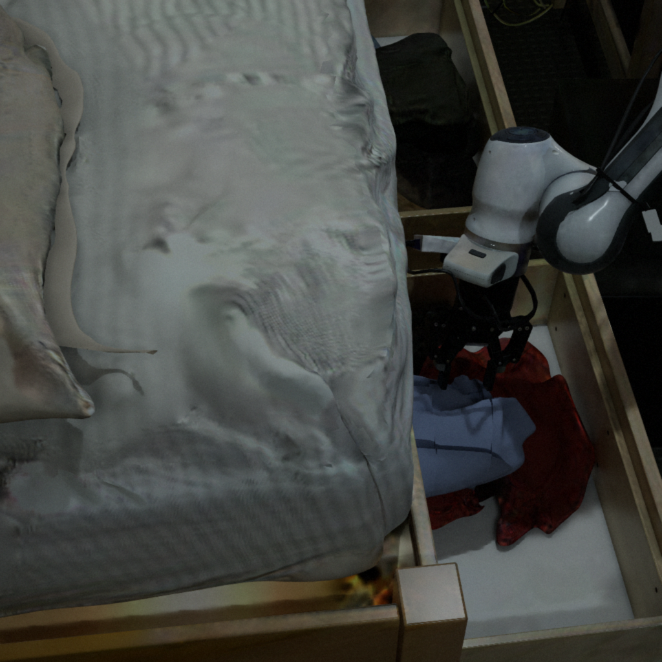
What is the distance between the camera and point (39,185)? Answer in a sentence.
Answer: Point (39,185) sits about 1.34m away.
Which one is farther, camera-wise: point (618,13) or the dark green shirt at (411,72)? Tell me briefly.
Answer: Point (618,13), I'd say.
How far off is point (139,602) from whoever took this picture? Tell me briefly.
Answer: About 1.37m.
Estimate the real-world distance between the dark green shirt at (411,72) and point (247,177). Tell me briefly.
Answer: Approximately 0.81m.
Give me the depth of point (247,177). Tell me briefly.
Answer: About 1.39m.
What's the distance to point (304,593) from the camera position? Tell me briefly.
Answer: Close to 1.38m.
